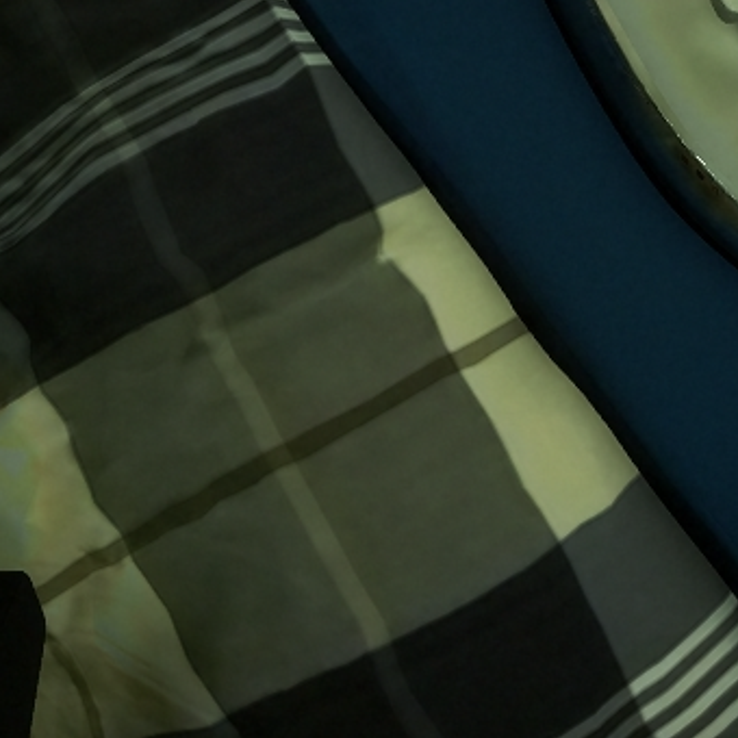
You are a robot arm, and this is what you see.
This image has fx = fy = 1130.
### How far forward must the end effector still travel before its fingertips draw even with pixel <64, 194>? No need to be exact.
12 inches.

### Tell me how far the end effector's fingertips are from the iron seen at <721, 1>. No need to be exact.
14 inches.

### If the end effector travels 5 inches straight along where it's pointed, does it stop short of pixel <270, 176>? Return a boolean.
True

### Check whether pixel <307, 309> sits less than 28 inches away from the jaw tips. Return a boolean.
True

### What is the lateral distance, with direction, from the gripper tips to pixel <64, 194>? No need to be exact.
6 inches left.

